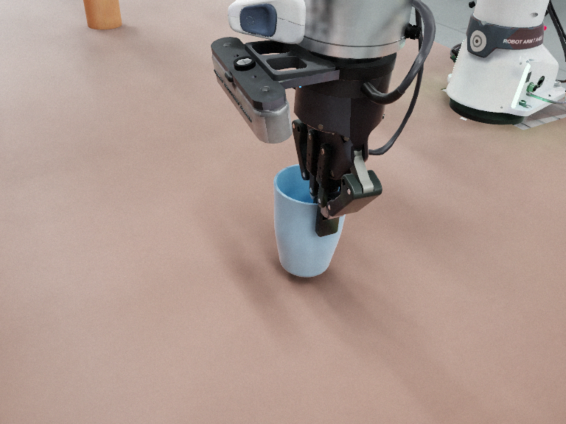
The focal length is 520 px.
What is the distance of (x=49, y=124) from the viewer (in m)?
0.864

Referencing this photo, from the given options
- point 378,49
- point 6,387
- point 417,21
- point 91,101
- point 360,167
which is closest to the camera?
point 378,49

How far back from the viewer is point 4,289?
55.2cm

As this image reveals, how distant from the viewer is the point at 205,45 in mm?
1219

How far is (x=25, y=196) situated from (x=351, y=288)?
44.6cm

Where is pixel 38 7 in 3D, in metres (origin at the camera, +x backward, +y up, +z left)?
(-1.431, 0.560, 0.669)

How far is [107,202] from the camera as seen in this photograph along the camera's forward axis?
0.689 m

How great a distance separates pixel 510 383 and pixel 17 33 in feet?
4.197

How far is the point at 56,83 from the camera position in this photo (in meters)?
1.006

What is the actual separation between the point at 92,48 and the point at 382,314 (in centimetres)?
95.7

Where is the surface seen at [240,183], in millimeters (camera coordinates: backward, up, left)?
(-736, 40, 60)

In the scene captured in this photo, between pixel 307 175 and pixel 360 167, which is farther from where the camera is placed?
pixel 307 175

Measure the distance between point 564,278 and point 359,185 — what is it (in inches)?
13.04

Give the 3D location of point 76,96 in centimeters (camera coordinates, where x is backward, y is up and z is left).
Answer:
(-95.9, 21.2, 37.9)

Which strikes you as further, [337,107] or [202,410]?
[202,410]

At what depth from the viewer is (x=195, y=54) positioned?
3.829 feet

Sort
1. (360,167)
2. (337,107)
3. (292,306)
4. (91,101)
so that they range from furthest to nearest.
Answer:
1. (91,101)
2. (292,306)
3. (360,167)
4. (337,107)

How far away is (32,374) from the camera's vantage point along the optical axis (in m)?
0.467

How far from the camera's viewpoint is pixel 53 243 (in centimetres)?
61.6

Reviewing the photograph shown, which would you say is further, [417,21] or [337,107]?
[417,21]

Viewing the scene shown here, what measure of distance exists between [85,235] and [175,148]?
0.770 feet

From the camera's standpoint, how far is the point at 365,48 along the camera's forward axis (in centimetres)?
35.7

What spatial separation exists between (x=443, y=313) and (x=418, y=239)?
0.407 feet
